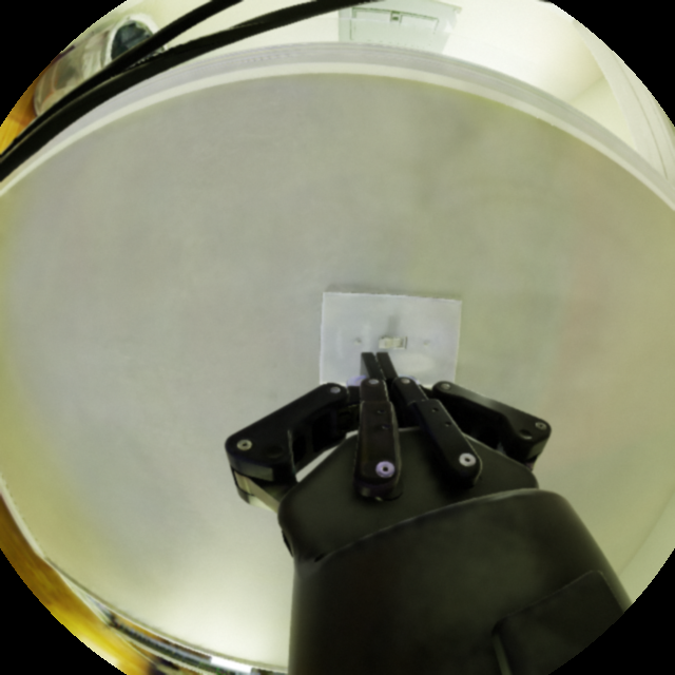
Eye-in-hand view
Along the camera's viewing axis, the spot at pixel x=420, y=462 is 8 centimeters out.
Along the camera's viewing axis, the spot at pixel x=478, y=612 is 2 centimeters out.
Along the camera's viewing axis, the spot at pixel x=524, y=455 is 8 centimeters out.
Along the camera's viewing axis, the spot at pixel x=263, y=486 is 7 centimeters out.
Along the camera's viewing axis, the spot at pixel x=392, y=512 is 6 centimeters out.
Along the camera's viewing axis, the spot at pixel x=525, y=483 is 6 centimeters out.
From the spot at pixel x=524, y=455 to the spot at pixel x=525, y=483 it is 2 centimeters.
